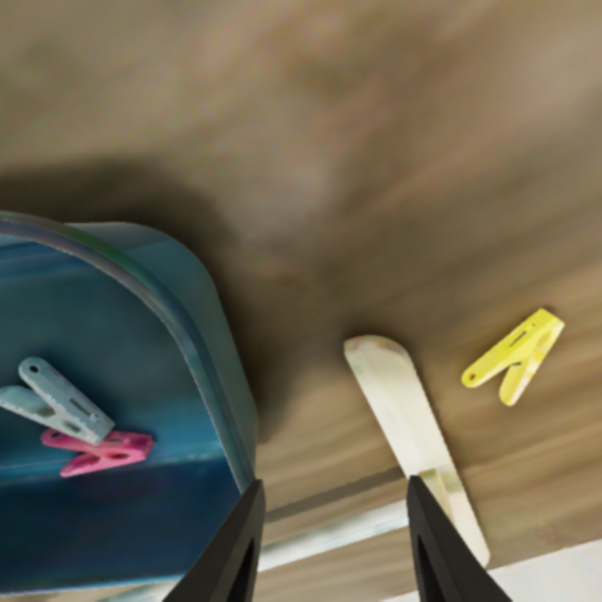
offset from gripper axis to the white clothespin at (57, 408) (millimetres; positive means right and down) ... -145, 19
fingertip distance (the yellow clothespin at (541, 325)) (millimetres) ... 125
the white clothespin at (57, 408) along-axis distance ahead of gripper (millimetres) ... 56
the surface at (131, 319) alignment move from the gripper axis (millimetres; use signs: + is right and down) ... -103, -26
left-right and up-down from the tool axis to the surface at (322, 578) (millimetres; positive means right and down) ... -12, 221
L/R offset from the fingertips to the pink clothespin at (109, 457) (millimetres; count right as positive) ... -129
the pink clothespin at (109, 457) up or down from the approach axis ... down
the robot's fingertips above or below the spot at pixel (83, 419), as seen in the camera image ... below
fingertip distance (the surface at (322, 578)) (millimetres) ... 233
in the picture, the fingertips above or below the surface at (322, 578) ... above
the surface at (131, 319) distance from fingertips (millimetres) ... 128
